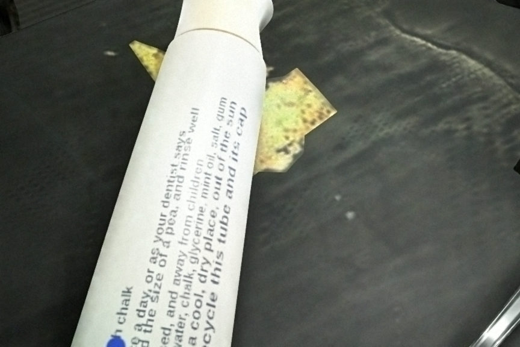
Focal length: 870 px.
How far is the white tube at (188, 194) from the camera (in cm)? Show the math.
Real size: about 3.8 cm
Endpoints: (121, 185), (249, 203)
Size in pixels = sqrt((249 - 121)^2 + (203 - 185)^2) = 129 px
Depth = focal length * real size / size in pixels = 870 * 3.8 / 129 = 25.6 cm
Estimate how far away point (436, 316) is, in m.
0.269
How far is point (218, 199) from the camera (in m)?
0.251
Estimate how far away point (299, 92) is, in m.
0.309
